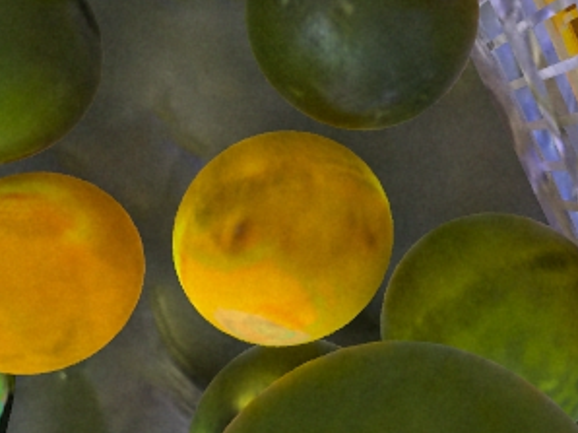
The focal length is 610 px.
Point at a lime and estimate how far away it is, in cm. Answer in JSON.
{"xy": [375, 14], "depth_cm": 13.1}
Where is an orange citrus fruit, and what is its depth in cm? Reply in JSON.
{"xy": [274, 220], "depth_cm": 13.6}
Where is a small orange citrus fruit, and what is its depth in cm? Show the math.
Location: (4, 261)
Edges: (32, 173), (32, 374)
Apparent size = 374 - 173 = 201 px
True size ~ 4.8 cm
Depth = focal length * true size / apparent size = 610 * 4.8 / 201 = 14.6 cm
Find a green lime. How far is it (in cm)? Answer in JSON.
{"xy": [28, 70], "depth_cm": 13.4}
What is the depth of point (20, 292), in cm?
13.4
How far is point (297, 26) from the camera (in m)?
0.14
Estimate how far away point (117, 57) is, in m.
0.18
